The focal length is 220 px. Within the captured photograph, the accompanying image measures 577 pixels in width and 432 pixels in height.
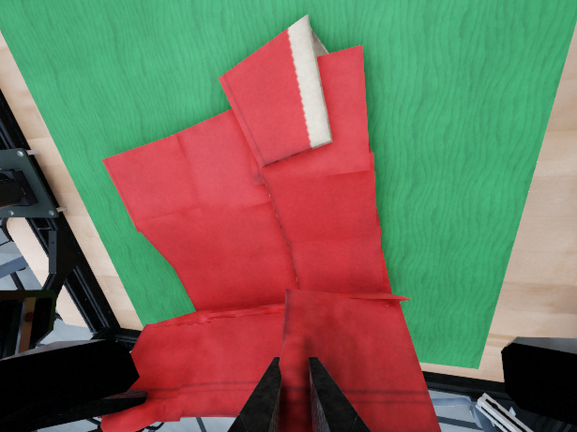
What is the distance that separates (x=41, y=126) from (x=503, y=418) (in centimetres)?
83.5

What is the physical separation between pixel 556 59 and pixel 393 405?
0.735 feet

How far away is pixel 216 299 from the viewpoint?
0.277 meters

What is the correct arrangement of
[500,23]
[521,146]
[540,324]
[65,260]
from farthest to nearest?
[65,260]
[540,324]
[521,146]
[500,23]

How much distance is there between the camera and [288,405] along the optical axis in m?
0.083

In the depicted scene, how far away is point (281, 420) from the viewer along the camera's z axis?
0.083 metres

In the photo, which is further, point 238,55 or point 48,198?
point 48,198

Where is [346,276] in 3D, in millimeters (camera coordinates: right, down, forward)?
(56, 59, 216)

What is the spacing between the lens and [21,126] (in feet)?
1.248

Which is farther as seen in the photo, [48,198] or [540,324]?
[48,198]

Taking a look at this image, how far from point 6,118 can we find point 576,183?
2.586 feet

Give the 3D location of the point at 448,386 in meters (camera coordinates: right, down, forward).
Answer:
(0.262, 0.279, 0.363)

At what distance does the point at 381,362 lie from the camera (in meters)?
0.129

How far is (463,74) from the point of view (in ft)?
0.489

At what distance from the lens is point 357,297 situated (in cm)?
15.3

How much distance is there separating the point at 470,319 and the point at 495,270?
2.28 inches

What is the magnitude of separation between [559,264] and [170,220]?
0.459 meters

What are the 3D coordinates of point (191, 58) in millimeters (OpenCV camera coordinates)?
(-78, -127, 183)

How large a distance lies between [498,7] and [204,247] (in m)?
0.289

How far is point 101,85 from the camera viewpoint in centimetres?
20.9

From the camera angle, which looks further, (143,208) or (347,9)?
(143,208)

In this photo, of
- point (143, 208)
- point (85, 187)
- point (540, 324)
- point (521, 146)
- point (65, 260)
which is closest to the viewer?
point (521, 146)

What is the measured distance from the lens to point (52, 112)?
0.763ft
